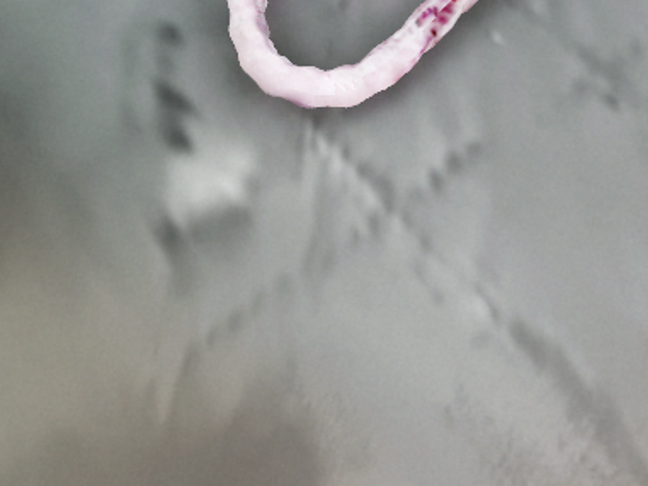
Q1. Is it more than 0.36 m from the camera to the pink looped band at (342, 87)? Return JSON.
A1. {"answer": false}

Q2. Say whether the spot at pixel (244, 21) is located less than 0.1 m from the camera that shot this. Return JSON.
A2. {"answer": false}

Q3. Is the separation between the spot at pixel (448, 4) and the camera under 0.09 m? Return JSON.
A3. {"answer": false}

